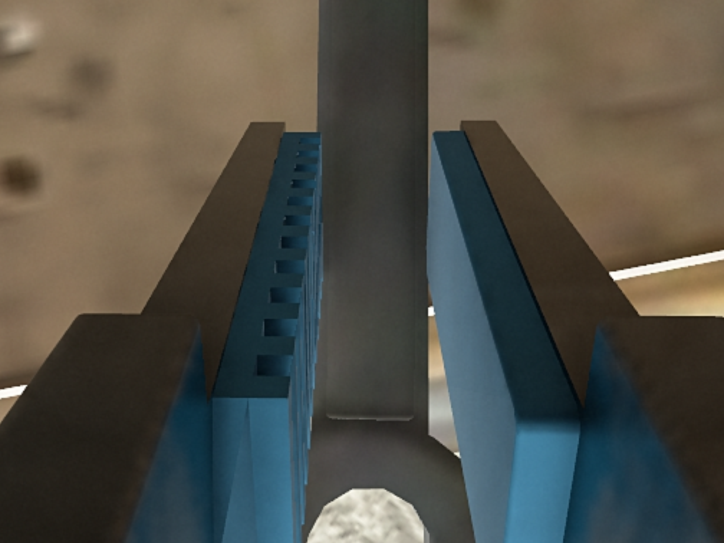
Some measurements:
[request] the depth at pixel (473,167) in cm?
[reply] Looks like 7.2 centimeters.
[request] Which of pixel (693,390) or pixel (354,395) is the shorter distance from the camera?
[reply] That would be pixel (693,390).
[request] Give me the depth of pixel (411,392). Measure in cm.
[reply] Looks like 8.6 centimeters.
